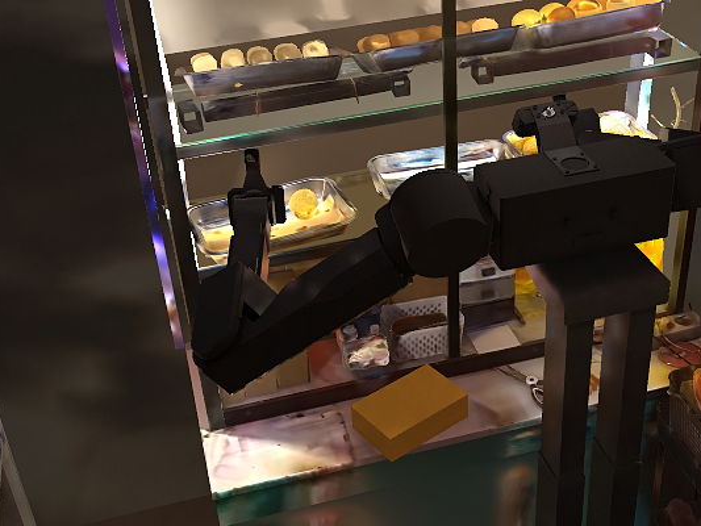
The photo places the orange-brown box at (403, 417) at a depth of 1.9 m.
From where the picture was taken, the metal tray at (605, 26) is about 1.8 m away.
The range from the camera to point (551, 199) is 1.4 m.
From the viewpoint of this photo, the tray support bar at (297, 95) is 1.8 m away.
